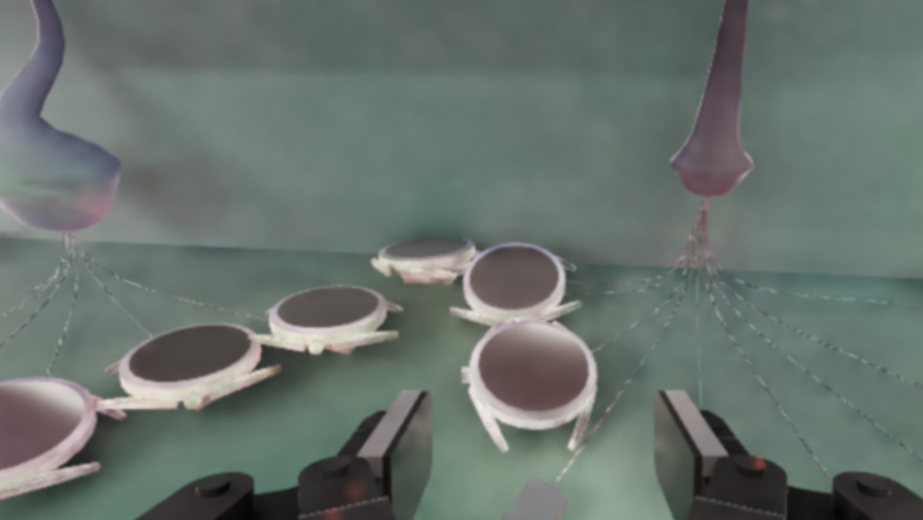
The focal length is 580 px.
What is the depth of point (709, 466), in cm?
11.0
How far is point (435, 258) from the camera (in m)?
0.27
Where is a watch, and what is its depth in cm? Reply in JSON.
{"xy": [510, 355], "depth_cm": 21.4}
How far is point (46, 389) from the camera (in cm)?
20.5
